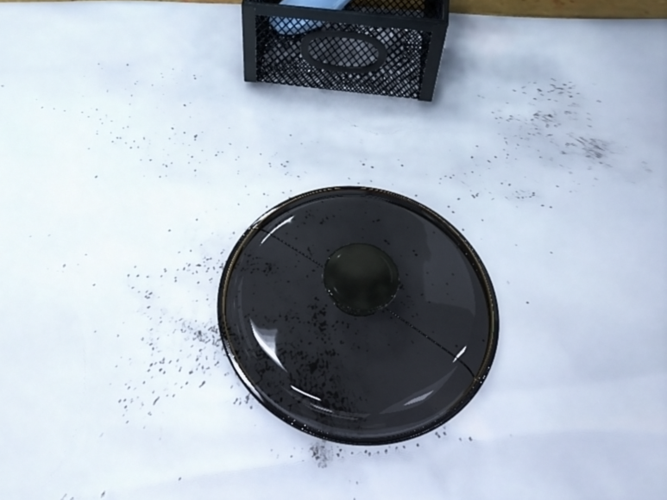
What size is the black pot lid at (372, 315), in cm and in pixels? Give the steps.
True span ≈ 12.1 cm
Edges: (217, 315), (498, 315)
Apparent span = 498 - 217 = 281 px
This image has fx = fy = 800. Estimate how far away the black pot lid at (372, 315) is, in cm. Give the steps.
Distance = focal length · true span / apparent span = 800 · 12.1 / 281 = 34.4 cm
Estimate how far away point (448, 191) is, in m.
0.393
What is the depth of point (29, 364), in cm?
35.7
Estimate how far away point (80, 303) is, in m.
0.371
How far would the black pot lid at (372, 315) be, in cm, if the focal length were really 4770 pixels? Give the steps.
Distance = focal length · true span / apparent span = 4770 · 12.1 / 281 = 205.4 cm
